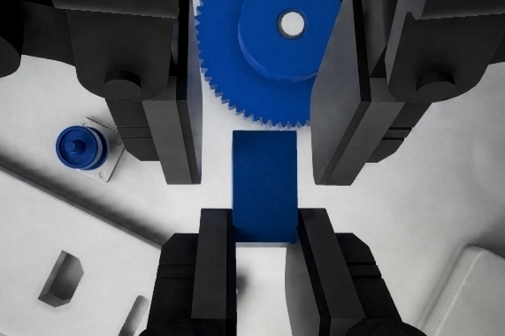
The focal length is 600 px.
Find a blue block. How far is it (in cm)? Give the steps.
Position in the image: (263, 199)
Edges: (264, 129), (264, 247)
Span in the image = 247 - 129 = 118 px
Actual span ~ 2.3 cm
Depth = focal length * actual span / span in the image = 600 * 2.3 / 118 = 11.7 cm
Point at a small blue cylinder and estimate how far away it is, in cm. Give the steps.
Position in the image: (78, 153)
Edges: (80, 169), (84, 126)
Span in the image = sqrt((84 - 80)**2 + (169 - 126)**2) = 43 px
Actual span ~ 1.3 cm
Depth = focal length * actual span / span in the image = 600 * 1.3 / 43 = 18.1 cm
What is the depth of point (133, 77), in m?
0.078
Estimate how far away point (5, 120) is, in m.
0.208
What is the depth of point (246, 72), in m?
0.197
